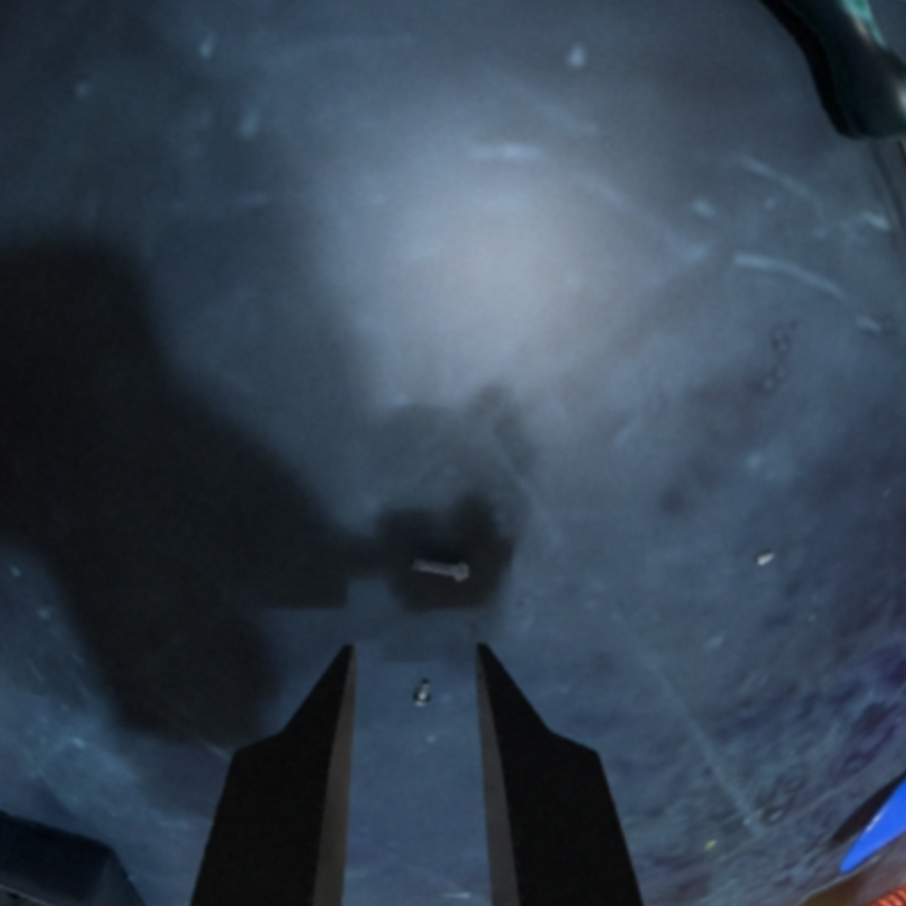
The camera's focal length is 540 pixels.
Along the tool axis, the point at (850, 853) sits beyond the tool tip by 6 mm.
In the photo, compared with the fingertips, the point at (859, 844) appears lower.
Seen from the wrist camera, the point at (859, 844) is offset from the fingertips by 209 mm to the right.
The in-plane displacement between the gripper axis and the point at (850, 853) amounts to 207 mm to the right and 154 mm down.
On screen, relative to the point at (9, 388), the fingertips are lower.
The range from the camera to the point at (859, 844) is 159 mm.
